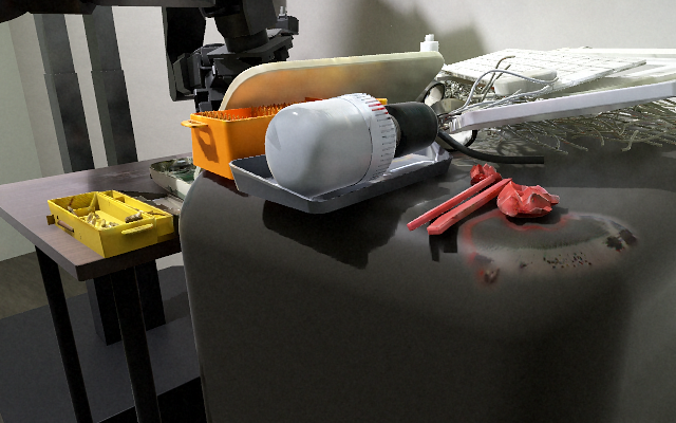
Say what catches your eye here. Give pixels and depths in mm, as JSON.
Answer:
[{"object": "yellow bit tray", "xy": [128, 234], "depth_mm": 462}, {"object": "white cylinder", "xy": [348, 149], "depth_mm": 306}, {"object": "white rectangular panel", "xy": [606, 104], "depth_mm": 315}]

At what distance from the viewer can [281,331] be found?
0.374 m

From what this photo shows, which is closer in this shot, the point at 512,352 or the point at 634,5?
the point at 512,352

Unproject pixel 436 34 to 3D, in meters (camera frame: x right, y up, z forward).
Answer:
(0.177, 0.317, 0.931)

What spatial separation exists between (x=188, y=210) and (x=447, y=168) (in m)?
0.217

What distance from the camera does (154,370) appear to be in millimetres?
1112

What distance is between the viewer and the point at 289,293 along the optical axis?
0.355 meters

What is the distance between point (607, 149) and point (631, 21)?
0.427 m

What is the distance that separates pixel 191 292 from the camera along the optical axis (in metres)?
0.457

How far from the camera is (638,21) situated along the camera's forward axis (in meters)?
0.722

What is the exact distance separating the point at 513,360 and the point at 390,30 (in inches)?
33.68

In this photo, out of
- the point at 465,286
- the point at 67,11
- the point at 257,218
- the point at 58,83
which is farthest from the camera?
the point at 58,83

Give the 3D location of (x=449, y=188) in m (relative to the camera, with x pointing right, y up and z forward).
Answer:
(0.074, 0.015, 0.346)

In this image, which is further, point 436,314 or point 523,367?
point 436,314

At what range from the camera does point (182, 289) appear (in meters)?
1.488

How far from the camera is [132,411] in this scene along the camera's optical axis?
1.003m

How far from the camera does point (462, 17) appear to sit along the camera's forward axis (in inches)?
35.09

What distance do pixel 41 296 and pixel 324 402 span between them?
2077 mm
